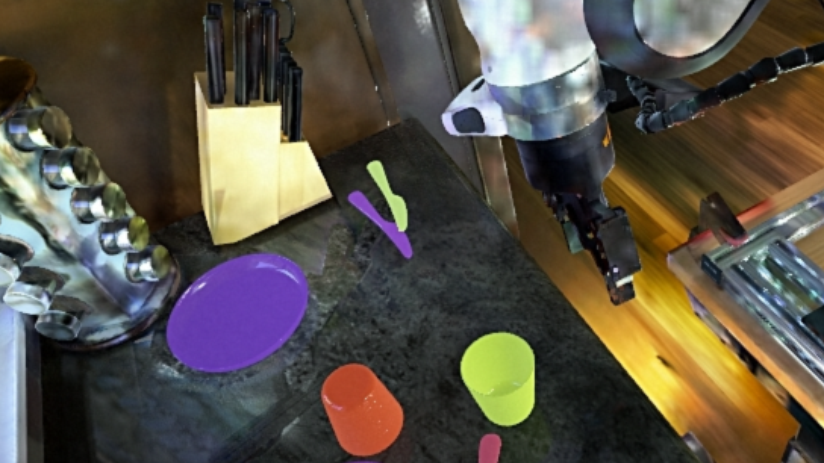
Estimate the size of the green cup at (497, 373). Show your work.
Physical span ~ 9.6 cm
Edges: (497, 333), (497, 423)
Apparent span = 423 - 333 = 90 px
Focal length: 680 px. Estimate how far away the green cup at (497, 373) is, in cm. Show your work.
Distance from the camera = focal length * physical span / apparent span = 680 * 9.6 / 90 = 72.5 cm
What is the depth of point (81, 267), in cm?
82.1
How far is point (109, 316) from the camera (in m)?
0.89
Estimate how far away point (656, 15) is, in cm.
37.2
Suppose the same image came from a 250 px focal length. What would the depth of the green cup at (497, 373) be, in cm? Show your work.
Distance from the camera = focal length * physical span / apparent span = 250 * 9.6 / 90 = 26.7 cm
